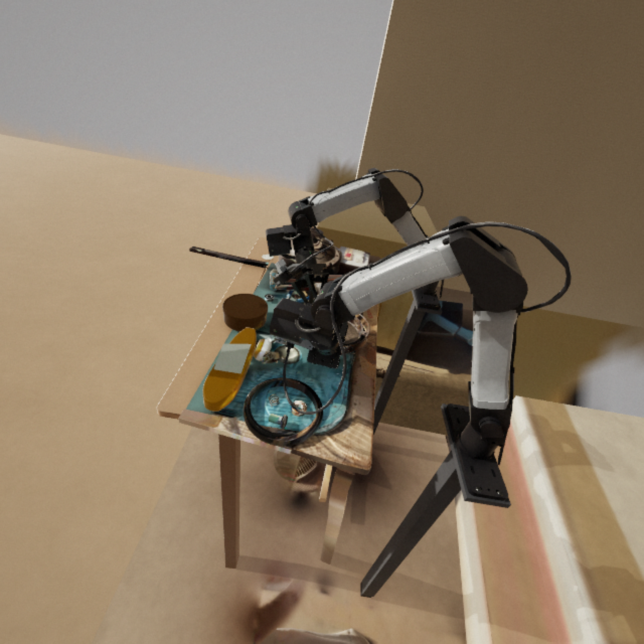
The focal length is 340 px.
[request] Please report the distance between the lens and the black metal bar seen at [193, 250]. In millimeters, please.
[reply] 1147 mm
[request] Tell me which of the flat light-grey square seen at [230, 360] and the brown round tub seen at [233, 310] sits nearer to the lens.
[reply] The flat light-grey square
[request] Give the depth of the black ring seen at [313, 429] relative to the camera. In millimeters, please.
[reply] 648 mm
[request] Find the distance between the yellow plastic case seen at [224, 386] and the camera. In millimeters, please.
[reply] 676 mm
